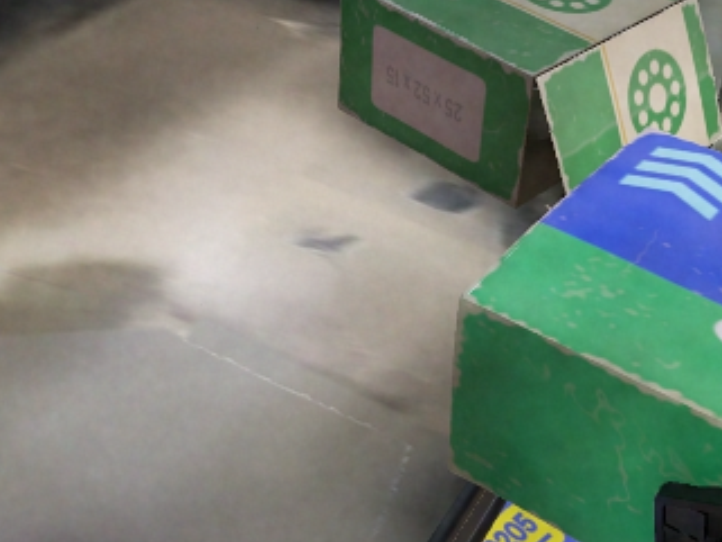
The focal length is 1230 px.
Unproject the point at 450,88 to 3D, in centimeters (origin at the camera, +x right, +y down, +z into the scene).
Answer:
(2.3, -4.6, 31.3)

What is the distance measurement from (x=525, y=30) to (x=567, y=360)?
0.141m

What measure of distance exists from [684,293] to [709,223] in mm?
20

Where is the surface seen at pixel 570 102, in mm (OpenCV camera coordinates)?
(50, -41, 297)

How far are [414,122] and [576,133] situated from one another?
4.9 centimetres

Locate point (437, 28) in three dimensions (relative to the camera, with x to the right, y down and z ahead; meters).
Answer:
(0.019, -0.061, 0.307)

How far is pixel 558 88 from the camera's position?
29.5cm

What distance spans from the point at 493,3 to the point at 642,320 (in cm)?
14.8

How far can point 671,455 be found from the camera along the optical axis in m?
0.184

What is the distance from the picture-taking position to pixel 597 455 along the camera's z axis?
0.194 metres

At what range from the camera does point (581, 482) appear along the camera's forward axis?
0.200 meters

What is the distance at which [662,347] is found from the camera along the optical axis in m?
0.187

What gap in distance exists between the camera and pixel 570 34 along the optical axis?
1.006ft

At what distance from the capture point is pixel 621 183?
0.720ft

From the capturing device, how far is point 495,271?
0.200m

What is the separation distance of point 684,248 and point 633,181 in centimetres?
2.0

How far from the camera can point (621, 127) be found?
0.310 meters
